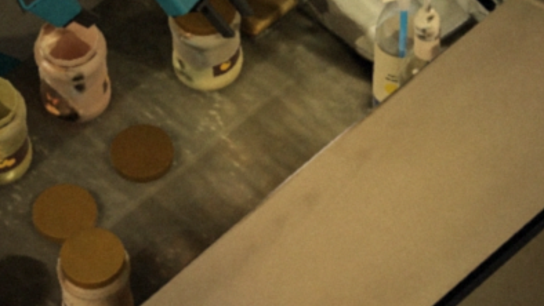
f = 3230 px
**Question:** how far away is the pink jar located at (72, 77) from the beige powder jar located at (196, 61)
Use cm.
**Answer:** roughly 19 centimeters

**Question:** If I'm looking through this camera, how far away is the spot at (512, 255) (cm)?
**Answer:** roughly 417 centimeters

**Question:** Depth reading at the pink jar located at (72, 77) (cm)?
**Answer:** roughly 454 centimeters

